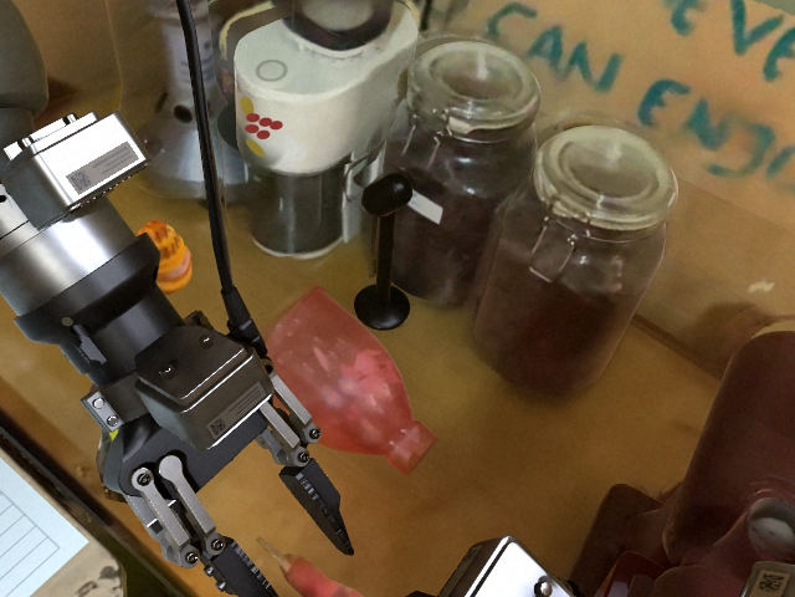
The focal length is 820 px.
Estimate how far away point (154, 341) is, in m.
0.35
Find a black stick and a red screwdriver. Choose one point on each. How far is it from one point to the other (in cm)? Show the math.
Black stick: at (380, 202), depth ≈ 63.1 cm
Red screwdriver: at (307, 576), depth ≈ 41.4 cm
Offset in the image plane ≈ 21.8 cm
Depth offset = 63.1 - 41.4 = 21.7 cm
Straight-line distance = √(offset in the image plane² + depth offset²) = √(21.8² + 21.7²) = 30.8 cm
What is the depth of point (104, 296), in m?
0.34
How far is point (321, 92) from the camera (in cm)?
60.0
